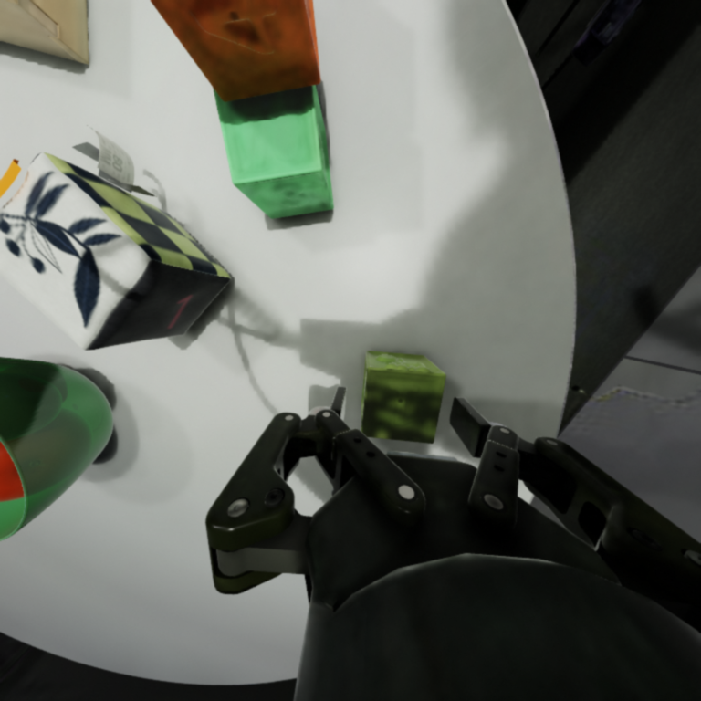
Depth of the spot at pixel (x=678, y=402) from the viewer? Don't use digits. -> sixty-nine centimetres
From the camera, how far is the spot at pixel (x=336, y=399)? Don't use digits. -> thirteen centimetres
Camera-to-green block at (x=412, y=412) range? Don't use digits. -> fifteen centimetres
If I'm looking through this camera, how far away is the spot at pixel (x=474, y=201)? Don't use digits. -> sixteen centimetres
How far into the scene is the spot at pixel (x=420, y=549), counting from the camera? Don't use digits. -> six centimetres
Tell me if the spot at pixel (x=612, y=319) is nearer to the camera than 50 centimetres. (Y/N) -> N
Let me know the depth of the spot at pixel (x=183, y=587). Don't use digits. -> twenty-nine centimetres
How far is the green block at (x=412, y=412) away from the spot at pixel (x=336, y=399)? Don't use digits. -> six centimetres
